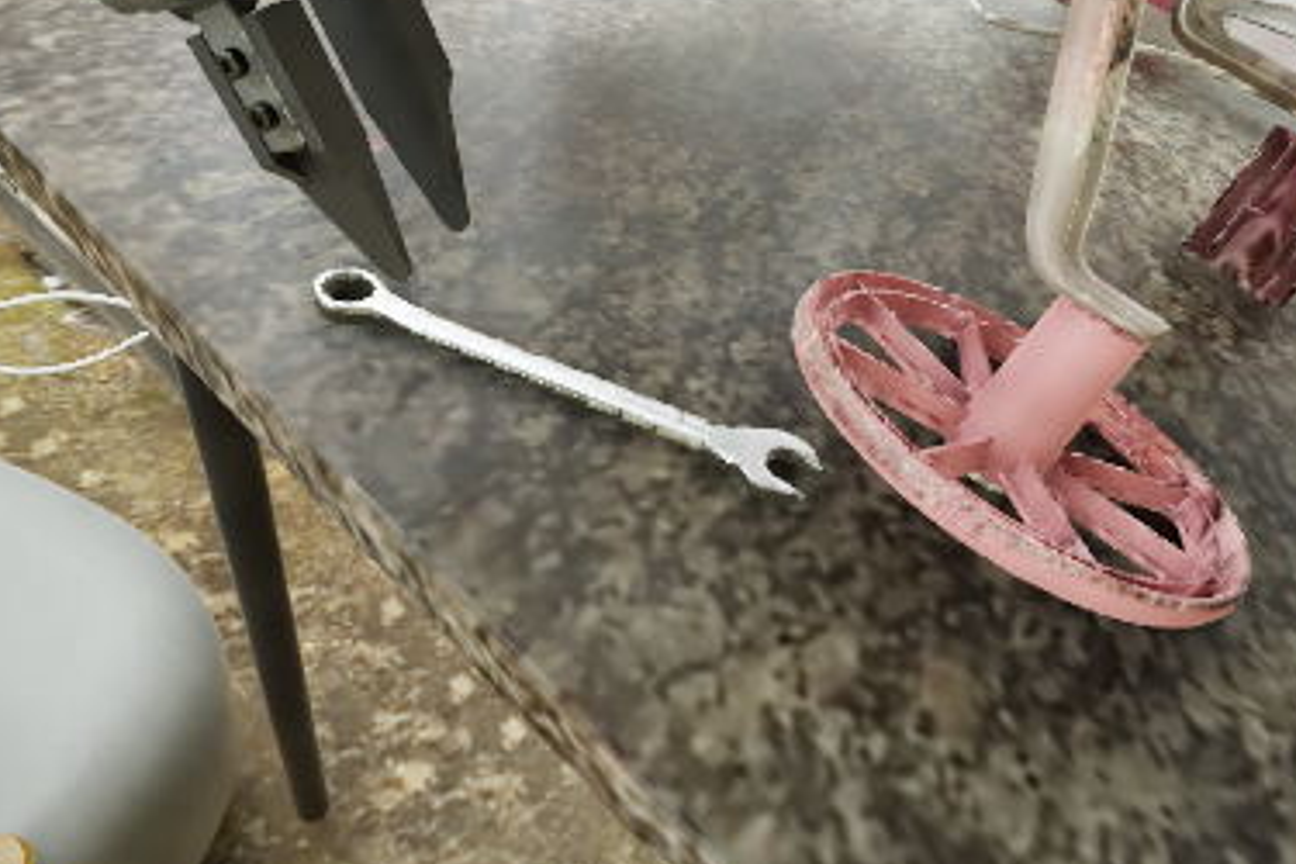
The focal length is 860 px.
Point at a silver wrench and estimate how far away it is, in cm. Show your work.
Pixel: (378, 309)
Edges: (318, 277), (766, 461)
Apparent size = √((766 − 318)² + (461 − 277)²) = 484 px
Physical size ≈ 13.1 cm
Distance from the camera = focal length × physical size ÷ apparent size = 860 × 13.1 ÷ 484 = 23.3 cm
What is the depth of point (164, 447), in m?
1.099
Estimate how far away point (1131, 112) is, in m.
0.494
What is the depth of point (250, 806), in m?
0.840
